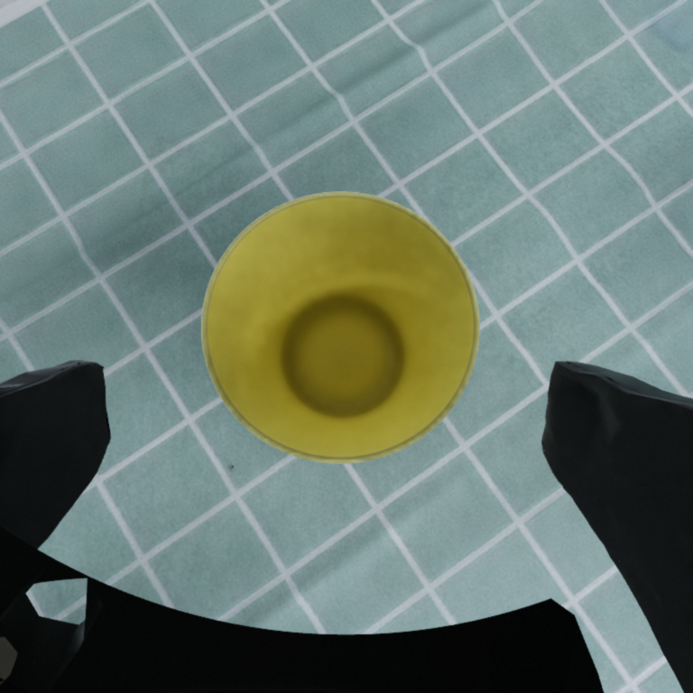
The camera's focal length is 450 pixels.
[INFO] the yellow cup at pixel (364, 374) forward distance from tips along the approach axis: 0.091 meters
[INFO] the spot at pixel (624, 84) forward distance from tips along the approach axis: 0.162 meters
[INFO] the spot at pixel (651, 247) forward distance from tips along the approach axis: 0.122 meters
